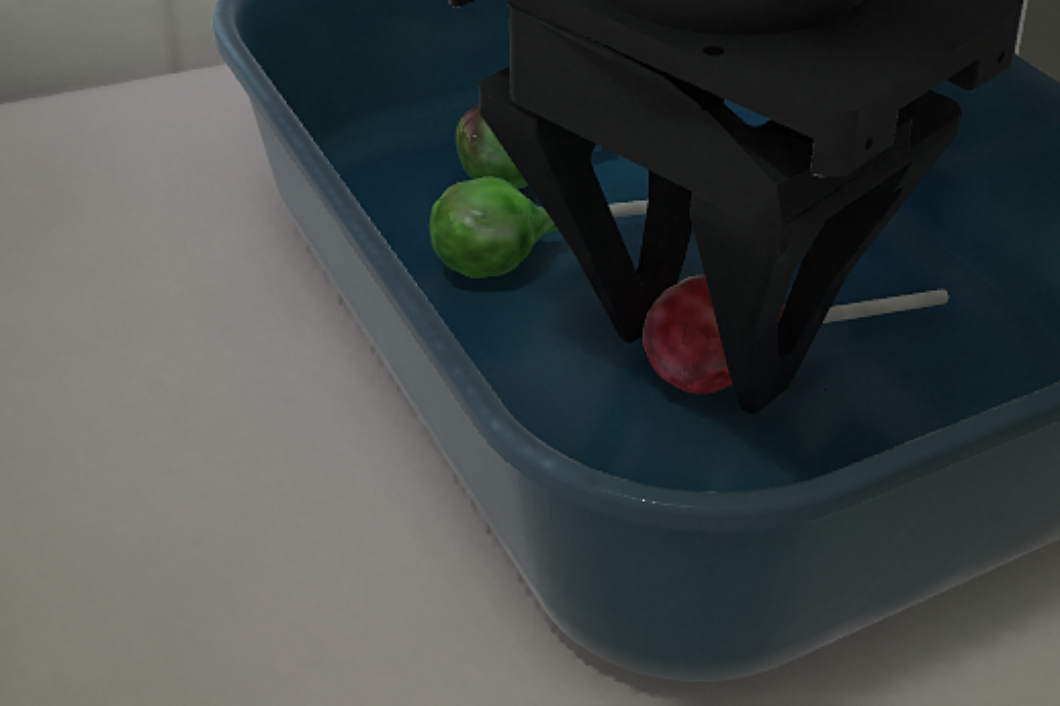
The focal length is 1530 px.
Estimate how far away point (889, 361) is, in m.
0.370
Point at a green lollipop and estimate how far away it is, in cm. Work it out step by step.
Location: (475, 244)
Endpoints: (443, 261), (521, 193)
Apparent size = √((521 - 443)² + (261 - 193)²) = 103 px
Actual size ≈ 2.6 cm
Distance = focal length × actual size / apparent size = 1530 × 2.6 / 103 = 38.6 cm
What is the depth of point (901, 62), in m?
0.275
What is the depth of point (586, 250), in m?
0.340
